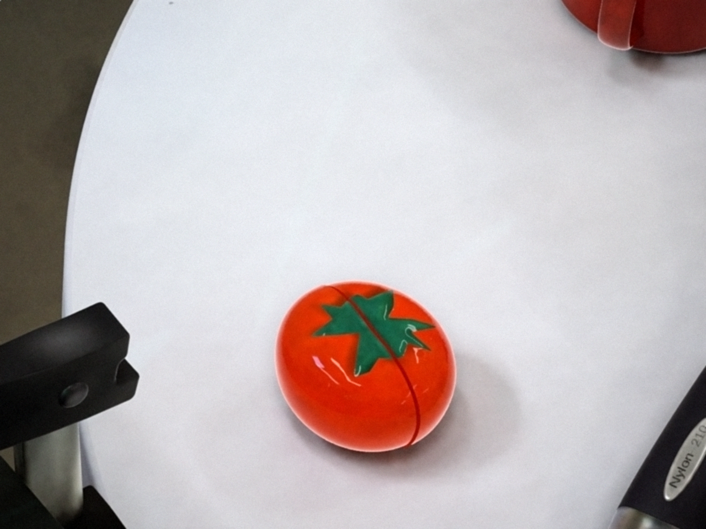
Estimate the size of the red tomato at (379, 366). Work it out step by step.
True span ≈ 5.9 cm
Edge pixels: (275, 366), (455, 366)
Span in the image = 455 - 275 = 180 px
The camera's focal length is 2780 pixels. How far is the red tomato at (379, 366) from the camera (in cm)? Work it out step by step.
Depth = focal length · true span / span in the image = 2780 · 5.9 / 180 = 91.1 cm
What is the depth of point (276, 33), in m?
1.08
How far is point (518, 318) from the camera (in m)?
0.98
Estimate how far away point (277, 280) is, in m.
0.98
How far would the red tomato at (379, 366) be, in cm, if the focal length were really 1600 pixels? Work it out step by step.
Depth = focal length · true span / span in the image = 1600 · 5.9 / 180 = 52.4 cm
